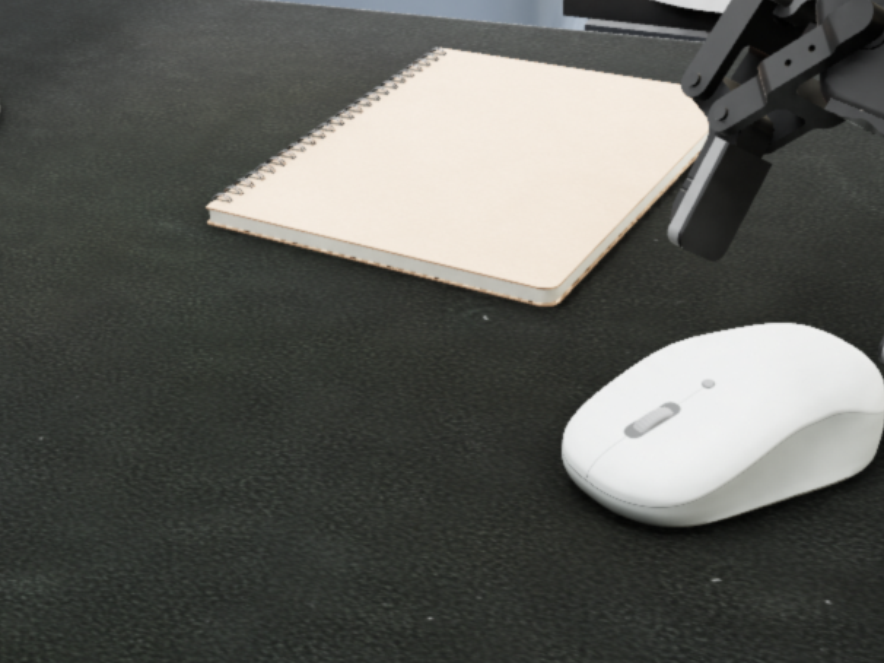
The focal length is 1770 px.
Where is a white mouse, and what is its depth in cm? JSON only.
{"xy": [810, 425], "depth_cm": 52.0}
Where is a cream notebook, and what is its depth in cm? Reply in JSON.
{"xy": [521, 178], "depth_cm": 73.3}
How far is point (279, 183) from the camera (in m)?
0.743
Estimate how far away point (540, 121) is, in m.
0.788
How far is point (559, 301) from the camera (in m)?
0.647
